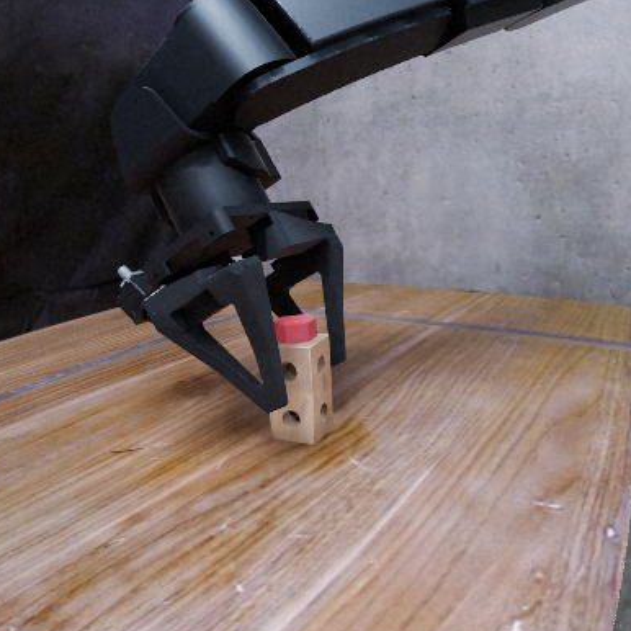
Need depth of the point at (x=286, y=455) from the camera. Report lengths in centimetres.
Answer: Approximately 28.4 centimetres.
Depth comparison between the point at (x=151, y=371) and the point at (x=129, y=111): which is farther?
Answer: The point at (x=151, y=371).
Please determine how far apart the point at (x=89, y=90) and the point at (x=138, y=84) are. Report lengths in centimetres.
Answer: Approximately 60.0 centimetres.
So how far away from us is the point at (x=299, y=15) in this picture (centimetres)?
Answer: Approximately 24.5 centimetres.
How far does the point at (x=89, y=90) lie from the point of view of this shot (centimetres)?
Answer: Approximately 74.1 centimetres.
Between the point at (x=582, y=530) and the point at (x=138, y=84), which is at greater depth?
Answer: The point at (x=138, y=84).
